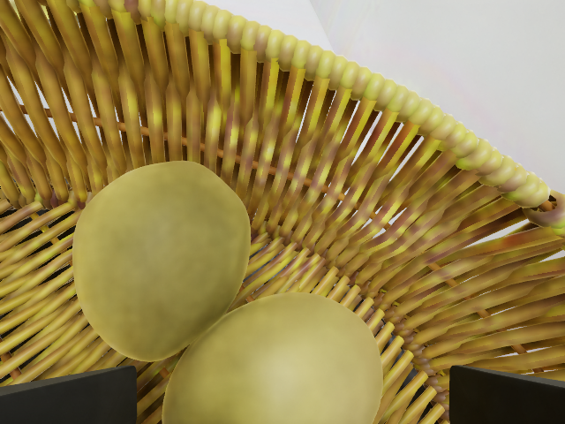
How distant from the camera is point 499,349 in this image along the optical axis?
10.8cm

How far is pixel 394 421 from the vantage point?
117mm

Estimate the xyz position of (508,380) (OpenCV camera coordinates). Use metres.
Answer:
(0.040, 0.030, 0.059)

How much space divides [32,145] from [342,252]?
0.360 ft

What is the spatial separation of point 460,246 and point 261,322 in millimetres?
61

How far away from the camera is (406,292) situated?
126 mm

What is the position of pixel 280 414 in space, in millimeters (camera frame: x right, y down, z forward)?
(0, 42, 69)

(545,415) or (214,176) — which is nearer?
(545,415)

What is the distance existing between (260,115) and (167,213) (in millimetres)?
36

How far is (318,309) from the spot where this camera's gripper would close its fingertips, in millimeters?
20

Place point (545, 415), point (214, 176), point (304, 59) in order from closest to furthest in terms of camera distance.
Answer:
point (545, 415) < point (304, 59) < point (214, 176)

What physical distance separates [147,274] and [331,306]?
48 mm

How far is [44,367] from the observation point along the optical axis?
9.9 cm

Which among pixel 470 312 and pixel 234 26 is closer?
pixel 234 26

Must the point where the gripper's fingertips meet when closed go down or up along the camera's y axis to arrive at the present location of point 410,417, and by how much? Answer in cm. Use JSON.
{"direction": "down", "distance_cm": 3.0}

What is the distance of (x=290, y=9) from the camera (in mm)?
201

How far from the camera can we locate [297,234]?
0.13 m

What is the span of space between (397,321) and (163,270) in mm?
97

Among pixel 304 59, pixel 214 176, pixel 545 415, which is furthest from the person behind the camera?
pixel 214 176

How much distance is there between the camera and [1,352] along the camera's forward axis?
0.319ft

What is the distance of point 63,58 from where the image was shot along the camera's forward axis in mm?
78

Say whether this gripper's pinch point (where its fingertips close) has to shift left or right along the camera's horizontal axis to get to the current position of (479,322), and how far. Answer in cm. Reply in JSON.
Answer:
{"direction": "right", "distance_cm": 6.0}

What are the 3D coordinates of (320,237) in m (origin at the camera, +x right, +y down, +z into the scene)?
(0.015, 0.010, 0.132)

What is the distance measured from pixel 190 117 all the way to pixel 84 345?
79 mm

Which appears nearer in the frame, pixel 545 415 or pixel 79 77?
pixel 545 415

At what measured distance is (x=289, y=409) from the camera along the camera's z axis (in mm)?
70

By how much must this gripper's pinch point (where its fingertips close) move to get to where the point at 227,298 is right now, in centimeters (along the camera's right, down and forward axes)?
(-1.7, -2.2, 0.4)
